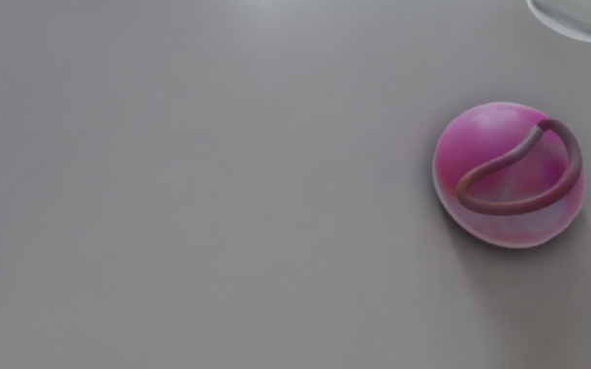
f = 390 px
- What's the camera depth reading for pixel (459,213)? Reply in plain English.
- The scene depth at pixel (459,213) is 123 millimeters.
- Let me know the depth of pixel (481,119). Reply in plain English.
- Pixel (481,119) appears at a camera distance of 119 millimeters.
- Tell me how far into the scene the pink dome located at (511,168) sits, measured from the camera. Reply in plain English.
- From the viewpoint of this photo, the pink dome located at (511,168) is 109 millimeters away.
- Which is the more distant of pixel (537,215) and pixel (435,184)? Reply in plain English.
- Between pixel (537,215) and pixel (435,184), the greater distance from the camera belongs to pixel (435,184).
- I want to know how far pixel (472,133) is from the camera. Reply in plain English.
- The z-distance from the camera to pixel (472,133) is 118 millimeters.
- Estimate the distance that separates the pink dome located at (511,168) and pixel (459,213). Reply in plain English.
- The Euclidean distance from the pink dome located at (511,168) to pixel (459,213) measures 22 millimeters.
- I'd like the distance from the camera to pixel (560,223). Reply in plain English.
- Looking through the camera, pixel (560,223) is about 112 millimeters away.
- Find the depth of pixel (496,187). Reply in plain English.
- By my estimate, pixel (496,187) is 111 millimeters from the camera.
